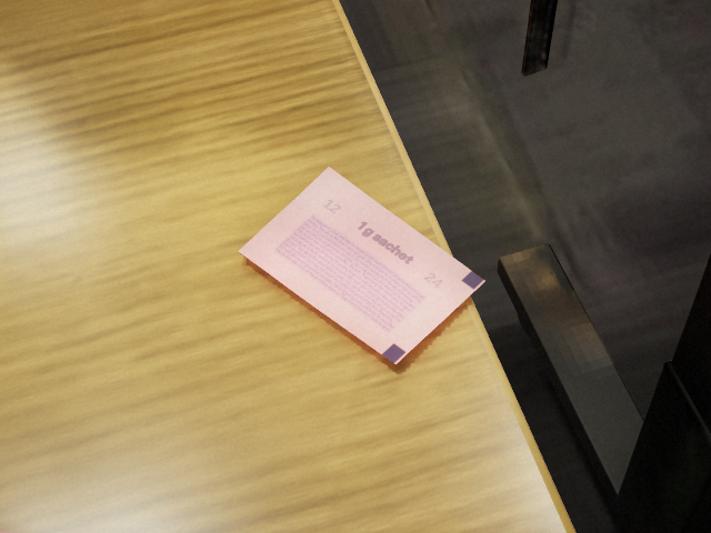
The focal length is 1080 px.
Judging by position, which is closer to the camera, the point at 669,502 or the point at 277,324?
the point at 277,324

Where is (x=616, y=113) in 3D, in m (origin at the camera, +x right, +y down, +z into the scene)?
(0.329, -0.193, 1.364)

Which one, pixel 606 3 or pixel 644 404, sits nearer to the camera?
pixel 644 404

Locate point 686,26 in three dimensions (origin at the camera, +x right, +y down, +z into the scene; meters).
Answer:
(0.444, -0.323, 1.449)

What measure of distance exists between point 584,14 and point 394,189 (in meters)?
1.260

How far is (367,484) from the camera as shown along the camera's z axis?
24.0 cm

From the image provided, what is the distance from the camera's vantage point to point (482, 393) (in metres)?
0.252

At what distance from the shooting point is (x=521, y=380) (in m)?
1.150

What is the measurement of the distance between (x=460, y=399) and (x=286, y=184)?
0.262 feet

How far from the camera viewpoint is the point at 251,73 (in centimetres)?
31.8

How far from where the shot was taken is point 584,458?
1.096 meters

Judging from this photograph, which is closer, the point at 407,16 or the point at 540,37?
the point at 540,37

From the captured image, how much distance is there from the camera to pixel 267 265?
27.3 centimetres

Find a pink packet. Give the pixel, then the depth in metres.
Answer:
[373, 268], 0.270 metres

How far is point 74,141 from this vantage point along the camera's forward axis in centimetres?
30.5

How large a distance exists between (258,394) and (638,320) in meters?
0.990

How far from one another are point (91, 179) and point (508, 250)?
3.230 ft

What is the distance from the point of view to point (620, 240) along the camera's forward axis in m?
1.250
